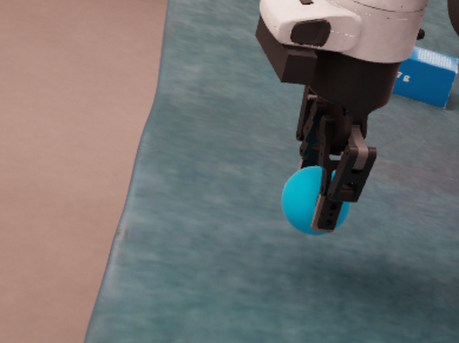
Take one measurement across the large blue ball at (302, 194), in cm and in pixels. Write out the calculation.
True size ≈ 5.7 cm
Endpoints: (300, 169), (306, 233)
Apparent size = √((306 − 300)² + (233 − 169)²) = 64 px
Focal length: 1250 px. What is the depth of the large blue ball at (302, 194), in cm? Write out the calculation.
Distance from the camera = focal length × true size / apparent size = 1250 × 5.7 / 64 = 111.3 cm
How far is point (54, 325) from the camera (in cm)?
217.6
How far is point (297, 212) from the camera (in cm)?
110.3
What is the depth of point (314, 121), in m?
1.100
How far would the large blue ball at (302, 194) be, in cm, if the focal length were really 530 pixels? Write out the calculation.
Distance from the camera = focal length × true size / apparent size = 530 × 5.7 / 64 = 47.2 cm
